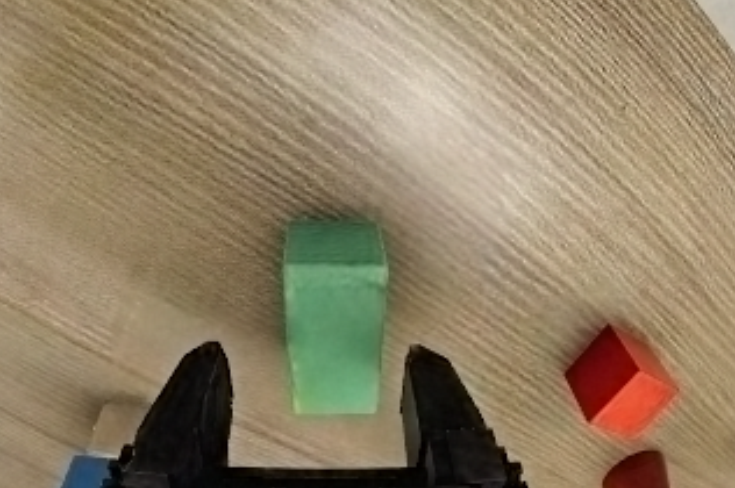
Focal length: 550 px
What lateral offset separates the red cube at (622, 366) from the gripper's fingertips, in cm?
It's 11.2 cm to the right.
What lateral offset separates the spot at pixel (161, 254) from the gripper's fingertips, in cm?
It's 5.4 cm to the left.
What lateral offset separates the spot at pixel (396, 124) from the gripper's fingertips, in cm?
It's 2.4 cm to the right.
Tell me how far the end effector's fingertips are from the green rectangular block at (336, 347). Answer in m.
Close to 0.012 m.
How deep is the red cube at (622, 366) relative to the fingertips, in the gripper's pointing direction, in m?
The red cube at (622, 366) is 0.020 m ahead.
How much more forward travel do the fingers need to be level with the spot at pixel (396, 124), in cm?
Close to 4.1 cm.
